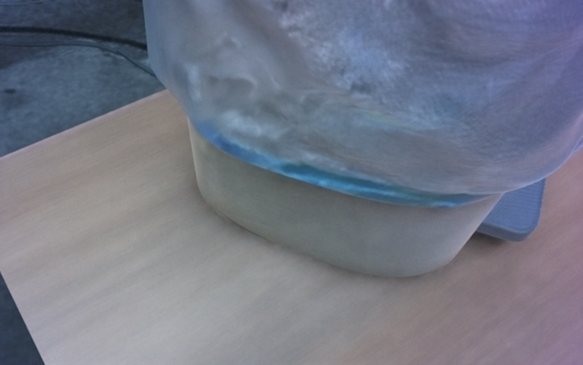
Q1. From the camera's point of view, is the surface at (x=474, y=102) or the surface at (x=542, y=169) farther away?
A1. the surface at (x=542, y=169)

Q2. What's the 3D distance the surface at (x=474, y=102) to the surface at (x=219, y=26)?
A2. 9 centimeters

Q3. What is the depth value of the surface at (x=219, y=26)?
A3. 20 centimeters

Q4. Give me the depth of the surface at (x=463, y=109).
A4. 18 centimeters

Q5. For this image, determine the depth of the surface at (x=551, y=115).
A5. 19 centimeters

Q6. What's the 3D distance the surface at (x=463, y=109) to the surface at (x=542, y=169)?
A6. 6 centimeters

